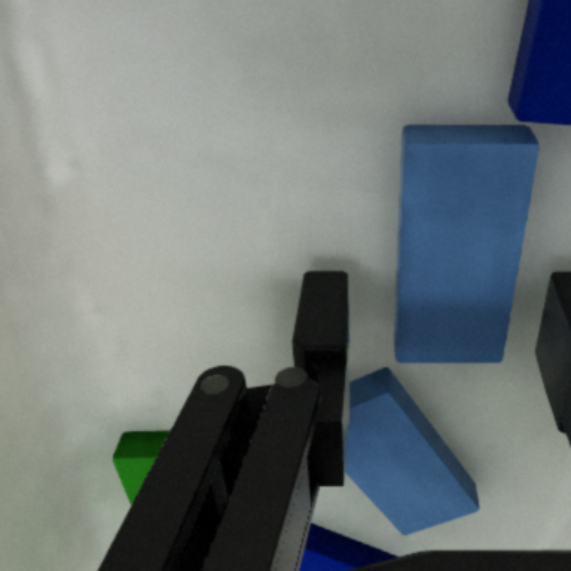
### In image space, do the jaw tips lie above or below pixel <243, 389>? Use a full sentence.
The jaw tips appear above pixel <243, 389> in the image.

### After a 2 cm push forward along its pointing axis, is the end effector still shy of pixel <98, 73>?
No

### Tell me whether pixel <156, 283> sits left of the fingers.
Yes

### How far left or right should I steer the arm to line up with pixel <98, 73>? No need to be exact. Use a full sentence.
The arm's lateral step to align the jaws with pixel <98, 73> is 5 cm to the left.

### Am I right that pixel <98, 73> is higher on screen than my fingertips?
Yes.

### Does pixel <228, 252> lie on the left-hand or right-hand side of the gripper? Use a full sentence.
Aligning the TCP with pixel <228, 252> requires a shift to the left.

